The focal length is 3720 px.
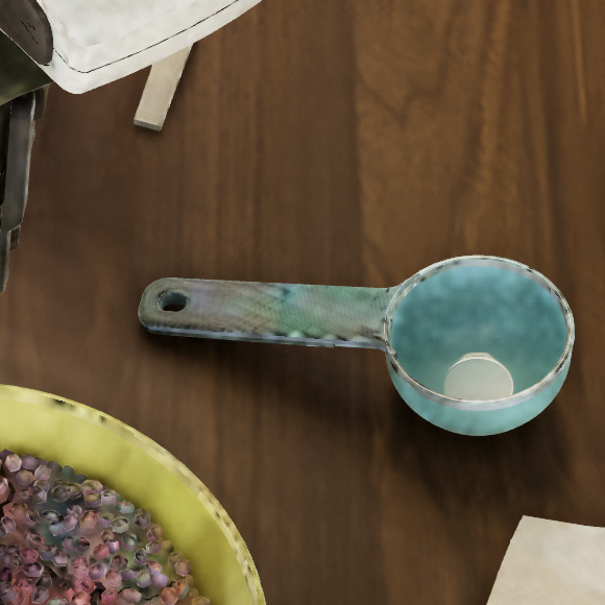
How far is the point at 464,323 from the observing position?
4.069ft

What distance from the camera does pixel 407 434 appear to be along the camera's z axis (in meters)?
1.221

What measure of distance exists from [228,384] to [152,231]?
68 millimetres

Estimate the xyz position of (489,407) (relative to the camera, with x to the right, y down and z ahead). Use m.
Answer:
(0.060, 0.033, 1.189)

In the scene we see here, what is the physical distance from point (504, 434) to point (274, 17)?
194 mm

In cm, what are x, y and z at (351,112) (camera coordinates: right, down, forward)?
(1.7, -6.7, 130.6)

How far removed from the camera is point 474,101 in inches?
51.85

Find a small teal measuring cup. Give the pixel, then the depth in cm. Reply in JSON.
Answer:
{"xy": [461, 362], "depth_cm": 123.7}

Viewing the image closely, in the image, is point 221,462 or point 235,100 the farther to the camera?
point 235,100

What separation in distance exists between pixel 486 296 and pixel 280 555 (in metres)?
0.119

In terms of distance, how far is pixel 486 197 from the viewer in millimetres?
1290

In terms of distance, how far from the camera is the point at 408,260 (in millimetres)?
1267

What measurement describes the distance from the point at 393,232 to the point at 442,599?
15.1 cm

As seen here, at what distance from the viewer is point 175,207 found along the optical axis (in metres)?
1.269

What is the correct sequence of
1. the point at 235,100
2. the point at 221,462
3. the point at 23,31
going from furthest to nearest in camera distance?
the point at 235,100, the point at 221,462, the point at 23,31

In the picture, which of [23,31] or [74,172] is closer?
[23,31]

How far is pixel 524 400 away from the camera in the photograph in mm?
1191

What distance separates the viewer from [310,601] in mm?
1174
